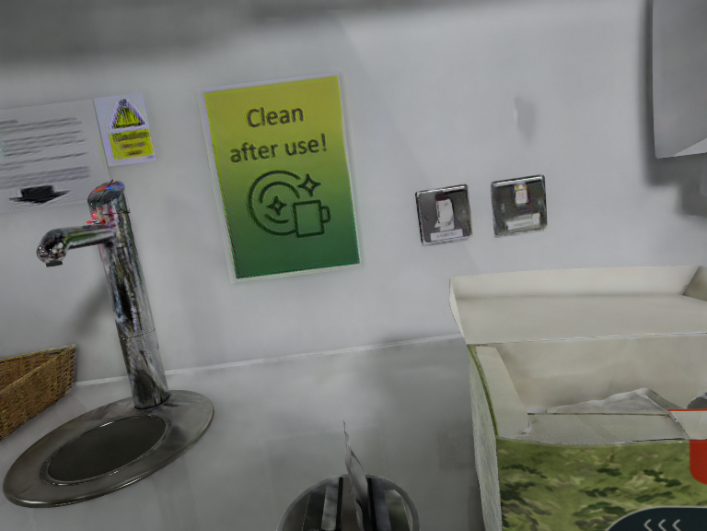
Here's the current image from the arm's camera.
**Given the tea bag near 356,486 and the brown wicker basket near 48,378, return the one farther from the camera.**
The brown wicker basket is the more distant one.

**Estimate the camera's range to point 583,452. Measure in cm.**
That's 20.1 cm.

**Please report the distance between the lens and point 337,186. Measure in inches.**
Roughly 24.5 in from the viewpoint.

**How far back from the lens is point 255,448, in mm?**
The camera is 432 mm from point 255,448.

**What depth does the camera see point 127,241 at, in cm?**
Around 51.7 cm.

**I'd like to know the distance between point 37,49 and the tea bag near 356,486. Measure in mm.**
I get 740 mm.

